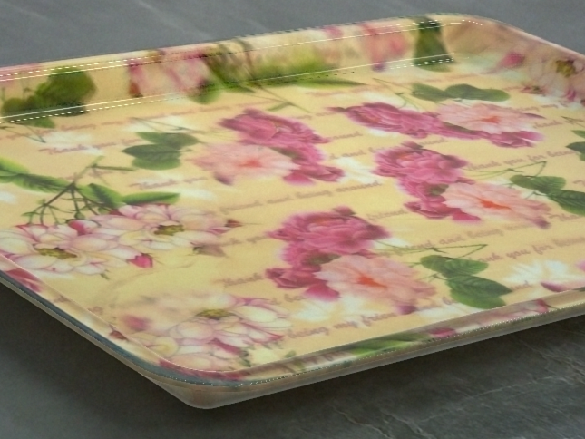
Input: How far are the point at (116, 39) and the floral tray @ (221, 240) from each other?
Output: Straight-line distance, the point at (116, 39) to the floral tray @ (221, 240): 20.3 centimetres.
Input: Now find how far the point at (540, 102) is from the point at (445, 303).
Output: As the crow flies, the point at (445, 303) to the point at (540, 102) is 19.6 centimetres.
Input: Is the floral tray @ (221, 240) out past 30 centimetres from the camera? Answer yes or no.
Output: yes
